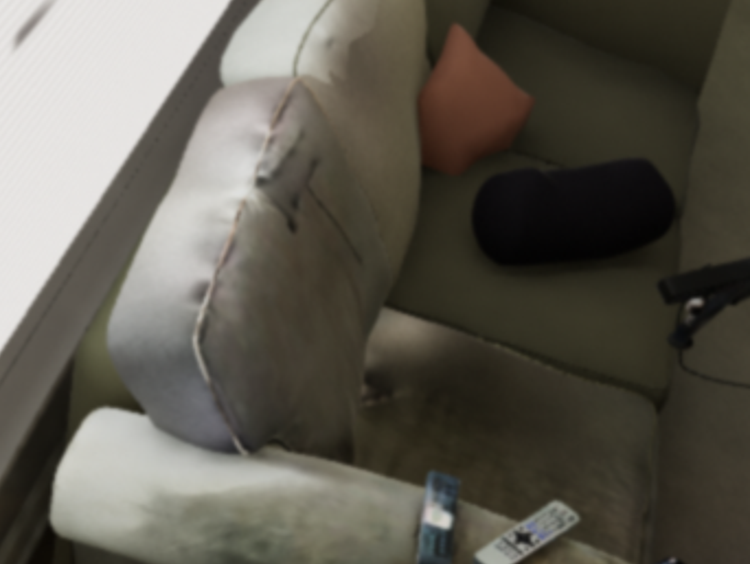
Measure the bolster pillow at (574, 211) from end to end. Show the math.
Actual size ~ 42.8 cm
Edge pixels: (471, 221), (675, 203)
Apparent size = sqrt((675 - 471)**2 + (221 - 203)**2) = 205 px
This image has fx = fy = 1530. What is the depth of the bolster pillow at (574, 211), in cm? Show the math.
Depth = focal length * actual size / apparent size = 1530 * 42.8 / 205 = 319.4 cm
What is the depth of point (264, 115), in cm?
249.6
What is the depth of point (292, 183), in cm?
244.9
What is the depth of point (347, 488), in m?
2.207
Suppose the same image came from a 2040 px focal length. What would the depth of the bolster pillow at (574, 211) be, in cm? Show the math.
Depth = focal length * actual size / apparent size = 2040 * 42.8 / 205 = 425.9 cm
